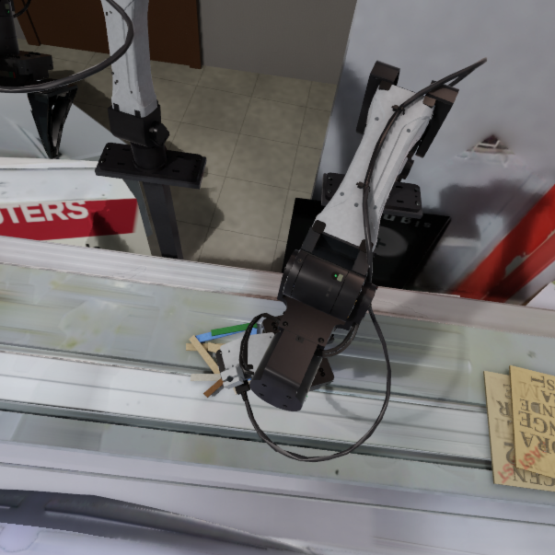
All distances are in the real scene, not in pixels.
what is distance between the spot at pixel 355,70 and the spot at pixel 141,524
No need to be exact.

About 112cm

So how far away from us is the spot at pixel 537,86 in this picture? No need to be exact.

About 105cm

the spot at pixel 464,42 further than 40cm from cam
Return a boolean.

True

